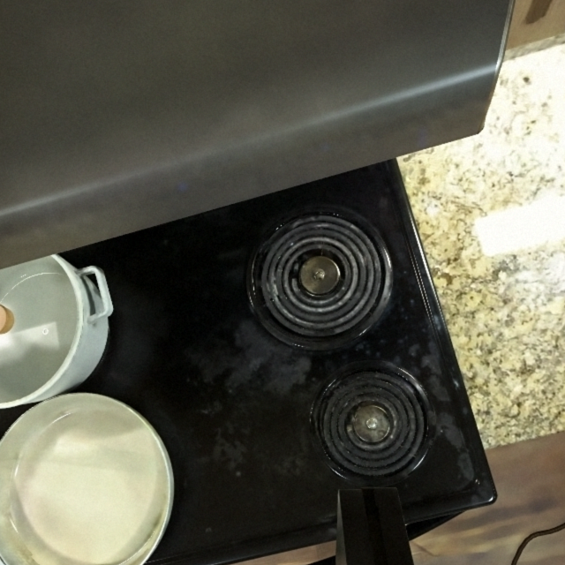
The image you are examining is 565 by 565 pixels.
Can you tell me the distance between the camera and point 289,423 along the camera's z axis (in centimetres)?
91.6

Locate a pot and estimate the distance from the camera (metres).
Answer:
[94,327], 0.912 metres

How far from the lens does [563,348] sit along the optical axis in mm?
924

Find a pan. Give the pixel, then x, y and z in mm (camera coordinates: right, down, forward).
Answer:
[98,453], at (-283, 263, 936)

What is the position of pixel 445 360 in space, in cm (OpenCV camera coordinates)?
(24.0, 11.5, 88.8)

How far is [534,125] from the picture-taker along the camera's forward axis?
100.2 centimetres

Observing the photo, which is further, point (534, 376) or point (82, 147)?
point (534, 376)

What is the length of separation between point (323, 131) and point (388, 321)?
78.4cm

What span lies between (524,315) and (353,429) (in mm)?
322

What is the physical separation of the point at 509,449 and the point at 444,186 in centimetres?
99.6

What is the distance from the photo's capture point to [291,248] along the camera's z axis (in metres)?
0.96

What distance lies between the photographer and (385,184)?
3.163 ft

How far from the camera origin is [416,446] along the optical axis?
86.6 cm

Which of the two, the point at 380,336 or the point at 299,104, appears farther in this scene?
the point at 380,336

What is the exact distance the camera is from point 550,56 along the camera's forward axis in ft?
3.35

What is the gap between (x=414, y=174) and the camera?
102.0cm

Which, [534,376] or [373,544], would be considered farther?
[534,376]

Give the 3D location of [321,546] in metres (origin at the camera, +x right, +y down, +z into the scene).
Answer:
(0.113, 0.757, 1.719)

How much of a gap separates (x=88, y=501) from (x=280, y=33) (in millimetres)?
915
